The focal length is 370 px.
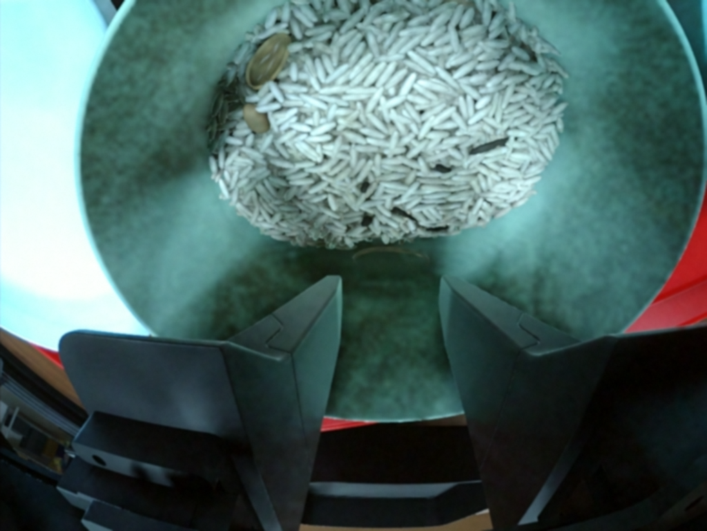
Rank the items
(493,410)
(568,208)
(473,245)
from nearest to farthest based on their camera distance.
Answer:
(493,410), (568,208), (473,245)

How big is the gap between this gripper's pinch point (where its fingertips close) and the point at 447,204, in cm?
3.3

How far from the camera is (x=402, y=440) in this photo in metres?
0.21

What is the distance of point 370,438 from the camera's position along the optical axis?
212 mm

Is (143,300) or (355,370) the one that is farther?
(355,370)

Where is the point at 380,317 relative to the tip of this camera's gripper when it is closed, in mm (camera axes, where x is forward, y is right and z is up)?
(7, -3, -9)

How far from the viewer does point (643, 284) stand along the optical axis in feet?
0.21

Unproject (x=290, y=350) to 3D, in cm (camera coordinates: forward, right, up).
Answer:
(6.1, -1.1, -1.5)

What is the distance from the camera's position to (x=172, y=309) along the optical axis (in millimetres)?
80

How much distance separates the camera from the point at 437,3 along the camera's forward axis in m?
0.06

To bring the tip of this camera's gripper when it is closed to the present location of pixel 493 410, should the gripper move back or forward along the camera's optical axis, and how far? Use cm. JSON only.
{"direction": "back", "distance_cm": 4.3}

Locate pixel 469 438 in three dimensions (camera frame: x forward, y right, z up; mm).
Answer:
(219, 78, -116)

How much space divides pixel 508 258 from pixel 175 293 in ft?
0.32

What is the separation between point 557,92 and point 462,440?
21.5cm

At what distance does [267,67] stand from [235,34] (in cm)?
1.3

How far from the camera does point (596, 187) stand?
0.08 meters

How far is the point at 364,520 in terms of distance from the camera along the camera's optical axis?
1.229 feet

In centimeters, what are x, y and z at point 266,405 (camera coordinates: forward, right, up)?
(5.0, -1.3, -2.0)

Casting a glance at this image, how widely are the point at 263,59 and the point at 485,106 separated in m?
0.05

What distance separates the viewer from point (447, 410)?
0.325 feet

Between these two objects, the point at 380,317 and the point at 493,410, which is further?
the point at 380,317

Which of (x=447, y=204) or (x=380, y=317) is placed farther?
(x=380, y=317)

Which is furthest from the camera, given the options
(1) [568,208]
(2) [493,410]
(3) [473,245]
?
(3) [473,245]

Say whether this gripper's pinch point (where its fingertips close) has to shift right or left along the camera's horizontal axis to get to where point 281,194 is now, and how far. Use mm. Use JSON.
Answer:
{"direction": "left", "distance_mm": 31}

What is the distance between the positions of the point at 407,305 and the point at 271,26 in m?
0.09

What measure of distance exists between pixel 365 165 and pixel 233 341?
0.05 metres

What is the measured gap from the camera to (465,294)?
0.09m
